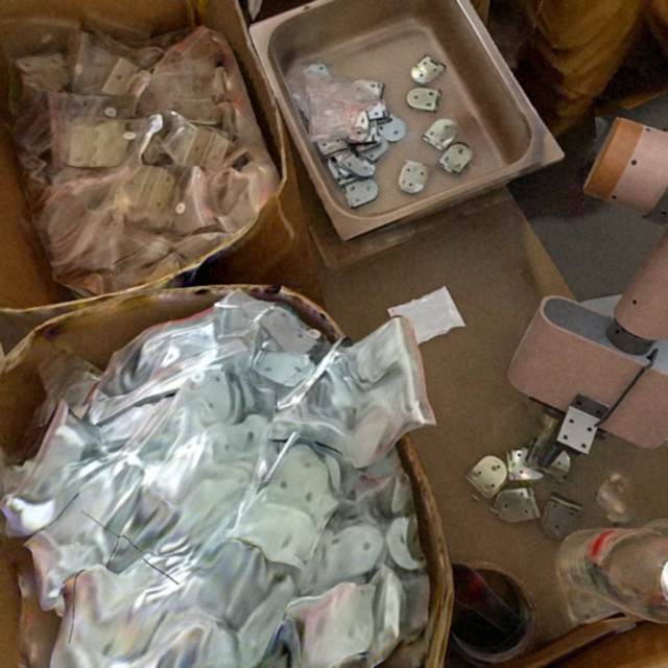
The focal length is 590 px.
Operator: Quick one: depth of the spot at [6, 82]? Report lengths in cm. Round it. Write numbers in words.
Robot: fifty-nine centimetres
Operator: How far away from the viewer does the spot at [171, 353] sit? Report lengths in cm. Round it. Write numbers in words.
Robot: forty-one centimetres
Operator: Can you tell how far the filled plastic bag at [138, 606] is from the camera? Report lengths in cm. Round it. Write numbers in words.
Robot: thirty-five centimetres
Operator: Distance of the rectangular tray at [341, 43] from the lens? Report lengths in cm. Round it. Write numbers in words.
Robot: seventy-eight centimetres
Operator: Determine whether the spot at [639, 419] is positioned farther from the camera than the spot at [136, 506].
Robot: yes
